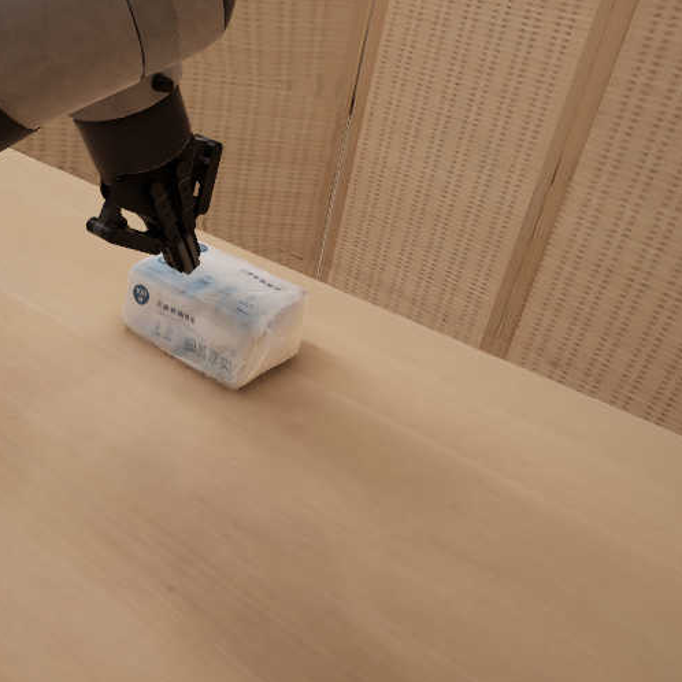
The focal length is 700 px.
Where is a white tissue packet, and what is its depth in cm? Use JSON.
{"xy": [248, 322], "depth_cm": 57.8}
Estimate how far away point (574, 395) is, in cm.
67.0
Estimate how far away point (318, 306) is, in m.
0.753
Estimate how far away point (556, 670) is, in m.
0.410
